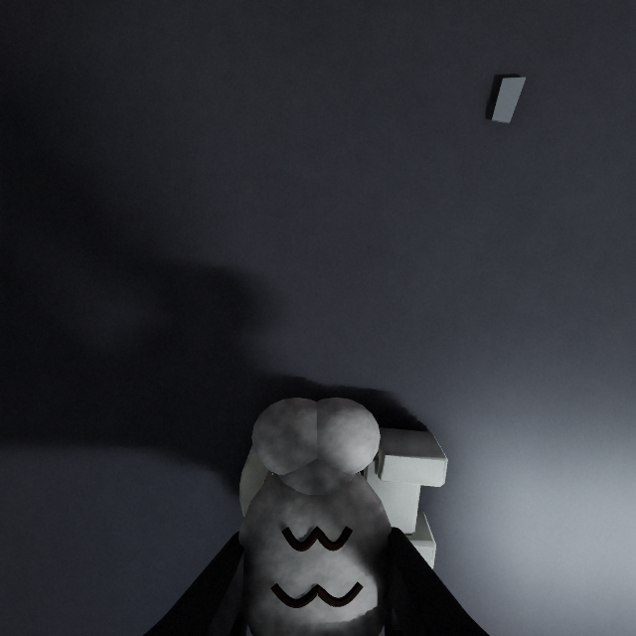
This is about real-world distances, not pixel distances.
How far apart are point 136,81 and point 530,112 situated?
98 mm

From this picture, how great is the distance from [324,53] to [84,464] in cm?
12.5

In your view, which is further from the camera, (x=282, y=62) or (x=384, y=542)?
(x=282, y=62)

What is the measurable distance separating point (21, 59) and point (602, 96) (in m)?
0.144

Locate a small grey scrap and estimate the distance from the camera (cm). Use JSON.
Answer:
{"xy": [500, 114], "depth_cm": 12.1}

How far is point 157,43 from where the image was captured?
122 mm

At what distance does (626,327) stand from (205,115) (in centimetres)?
12.1

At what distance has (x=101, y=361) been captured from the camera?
13.3 cm

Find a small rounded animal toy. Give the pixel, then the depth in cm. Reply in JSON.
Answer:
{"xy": [306, 590], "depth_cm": 9.1}

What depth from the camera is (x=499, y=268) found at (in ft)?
0.421

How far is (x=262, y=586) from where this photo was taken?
9.3 cm

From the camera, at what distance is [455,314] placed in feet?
0.427

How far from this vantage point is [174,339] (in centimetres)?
13.2

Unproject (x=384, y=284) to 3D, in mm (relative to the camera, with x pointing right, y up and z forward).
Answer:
(17, 9, 129)

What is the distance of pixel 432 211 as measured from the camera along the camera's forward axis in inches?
4.99

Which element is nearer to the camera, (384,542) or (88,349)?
(384,542)

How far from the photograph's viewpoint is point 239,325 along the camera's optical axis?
13.1 centimetres

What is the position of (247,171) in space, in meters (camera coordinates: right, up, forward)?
(-0.018, 0.037, 0.126)
